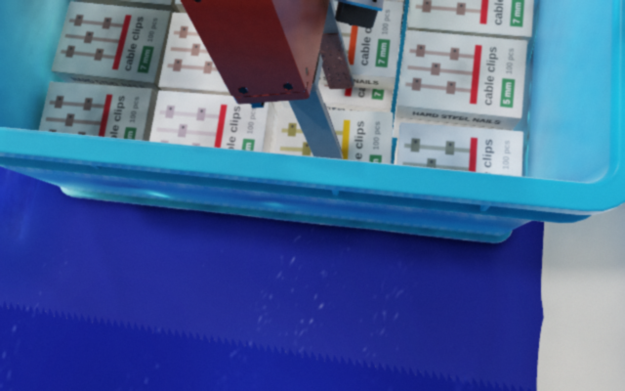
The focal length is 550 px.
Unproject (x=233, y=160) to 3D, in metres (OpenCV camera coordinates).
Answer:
(-0.039, -0.017, 0.275)

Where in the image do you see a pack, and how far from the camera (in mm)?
(496, 73), 426 mm

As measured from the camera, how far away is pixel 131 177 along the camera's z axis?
1.050ft

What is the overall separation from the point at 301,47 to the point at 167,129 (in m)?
0.196

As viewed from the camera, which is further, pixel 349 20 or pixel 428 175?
pixel 349 20

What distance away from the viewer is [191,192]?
1.402 feet

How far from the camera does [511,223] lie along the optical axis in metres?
0.388

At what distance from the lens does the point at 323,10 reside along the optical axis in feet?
1.056

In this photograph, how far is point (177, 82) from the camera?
0.450 meters

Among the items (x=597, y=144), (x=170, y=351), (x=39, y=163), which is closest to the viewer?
(x=597, y=144)

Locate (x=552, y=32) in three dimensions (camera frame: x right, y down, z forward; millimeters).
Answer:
(168, -114, 385)

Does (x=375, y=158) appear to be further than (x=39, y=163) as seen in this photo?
Yes

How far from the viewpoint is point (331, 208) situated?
424 millimetres

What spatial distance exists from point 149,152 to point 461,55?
266 mm

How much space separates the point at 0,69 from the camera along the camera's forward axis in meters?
0.415

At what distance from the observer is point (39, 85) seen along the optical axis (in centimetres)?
46.0

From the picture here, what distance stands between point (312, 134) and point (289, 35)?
0.122m

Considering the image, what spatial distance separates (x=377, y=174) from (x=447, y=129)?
17.3 centimetres
